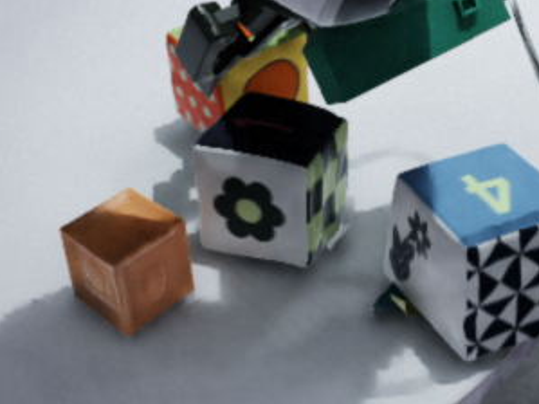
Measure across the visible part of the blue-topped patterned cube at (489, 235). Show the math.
Actual span: about 12.3 cm
Opposite edges: (467, 360), (506, 144)
Span in pixels = sqrt((506 - 467)^2 + (360 - 144)^2) = 219 px
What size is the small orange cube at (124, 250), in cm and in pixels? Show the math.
Actual span: about 7.4 cm
Opposite edges: (97, 205), (162, 312)
Span in pixels = sqrt((162 - 97)^2 + (312 - 205)^2) = 125 px
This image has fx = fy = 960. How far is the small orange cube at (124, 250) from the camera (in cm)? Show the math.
Depth = focal length * actual span / span in pixels = 960 * 7.4 / 125 = 56.8 cm
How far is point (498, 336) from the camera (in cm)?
51.3
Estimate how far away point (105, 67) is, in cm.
85.3
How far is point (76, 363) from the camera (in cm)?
54.5
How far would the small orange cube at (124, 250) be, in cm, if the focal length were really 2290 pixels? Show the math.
Depth = focal length * actual span / span in pixels = 2290 * 7.4 / 125 = 135.6 cm
